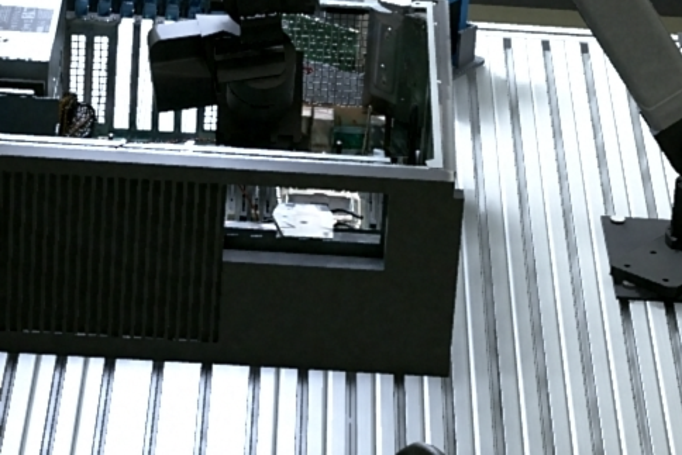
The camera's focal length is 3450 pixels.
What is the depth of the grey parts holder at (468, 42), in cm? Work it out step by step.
True span ≈ 5.1 cm
Opposite edges: (466, 74), (476, 24)
Span in the image = √((476 - 466)² + (74 - 24)²) = 51 px
Distance = focal length · true span / span in the image = 3450 · 5.1 / 51 = 345.0 cm
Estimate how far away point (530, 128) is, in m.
3.288
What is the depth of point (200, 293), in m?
2.740
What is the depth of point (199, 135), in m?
3.139
